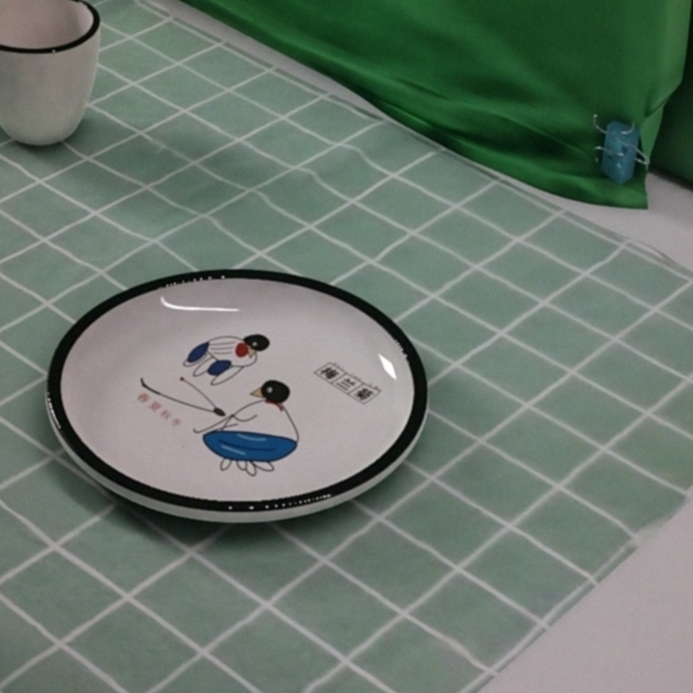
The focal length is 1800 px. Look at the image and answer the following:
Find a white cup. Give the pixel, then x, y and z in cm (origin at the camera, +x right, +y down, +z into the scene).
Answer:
[33, 58], at (-17.9, -16.5, 102.7)

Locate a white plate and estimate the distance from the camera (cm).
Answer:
(164, 364), 91.7 cm

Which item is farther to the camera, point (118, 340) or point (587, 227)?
point (587, 227)

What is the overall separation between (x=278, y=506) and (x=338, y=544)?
37 mm

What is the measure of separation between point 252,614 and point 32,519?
118 mm

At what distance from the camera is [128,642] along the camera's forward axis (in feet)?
2.550

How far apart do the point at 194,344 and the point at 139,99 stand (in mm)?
263

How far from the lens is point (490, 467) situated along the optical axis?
878 millimetres

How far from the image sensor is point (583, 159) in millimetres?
1076

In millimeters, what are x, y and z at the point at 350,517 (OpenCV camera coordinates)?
(2, 80, 846)

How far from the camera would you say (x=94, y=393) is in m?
0.893

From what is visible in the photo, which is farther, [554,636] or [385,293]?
[385,293]

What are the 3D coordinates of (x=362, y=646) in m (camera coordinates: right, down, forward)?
(0.007, 0.130, 0.782)

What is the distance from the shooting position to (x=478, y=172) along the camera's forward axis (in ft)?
3.577

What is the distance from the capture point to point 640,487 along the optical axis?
87.3cm

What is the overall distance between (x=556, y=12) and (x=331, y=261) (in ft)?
0.647

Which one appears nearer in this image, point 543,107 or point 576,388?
point 576,388

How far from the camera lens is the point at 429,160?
3.601 feet

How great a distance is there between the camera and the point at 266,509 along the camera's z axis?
2.669ft
